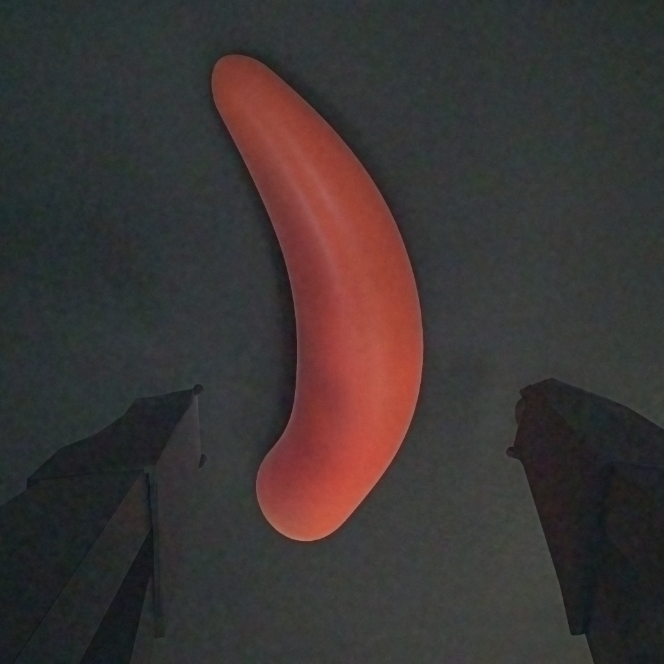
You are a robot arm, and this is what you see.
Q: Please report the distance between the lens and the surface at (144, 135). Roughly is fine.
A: About 9 cm.
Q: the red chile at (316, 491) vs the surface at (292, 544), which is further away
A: The surface at (292, 544).
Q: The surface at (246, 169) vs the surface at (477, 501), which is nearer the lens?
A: The surface at (246, 169).
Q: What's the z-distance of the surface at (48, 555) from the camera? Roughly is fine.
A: About 6 cm.
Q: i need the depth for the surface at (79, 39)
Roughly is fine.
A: About 9 cm.
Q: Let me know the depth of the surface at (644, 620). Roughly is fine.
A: About 8 cm.
